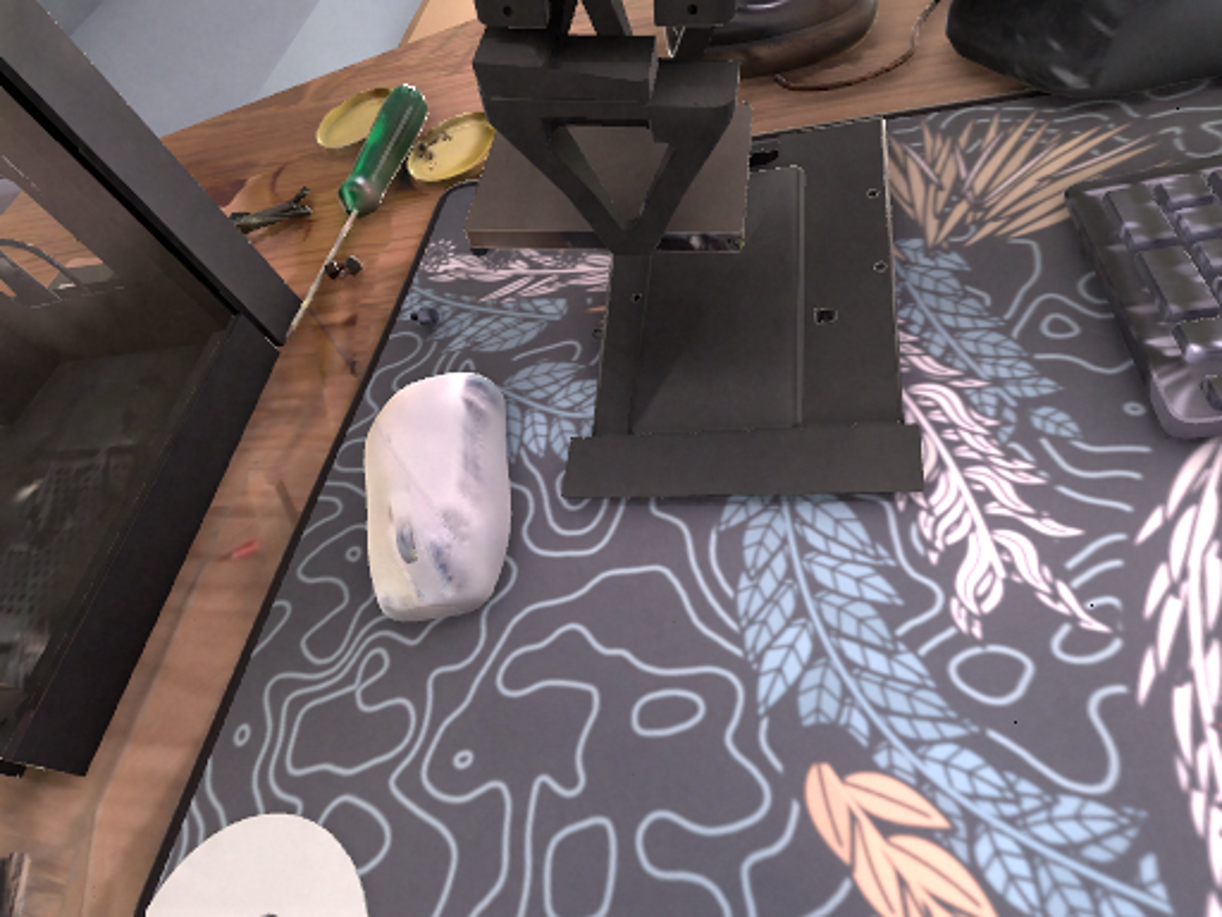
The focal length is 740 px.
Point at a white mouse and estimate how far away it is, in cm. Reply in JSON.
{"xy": [464, 495], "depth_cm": 29.1}
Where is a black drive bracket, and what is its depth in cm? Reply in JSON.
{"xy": [690, 402], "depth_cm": 31.3}
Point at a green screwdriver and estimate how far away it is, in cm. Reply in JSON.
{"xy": [387, 134], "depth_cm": 49.7}
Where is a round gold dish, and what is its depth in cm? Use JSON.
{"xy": [468, 125], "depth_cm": 50.7}
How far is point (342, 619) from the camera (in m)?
0.314
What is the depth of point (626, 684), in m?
0.262
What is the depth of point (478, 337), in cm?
38.5
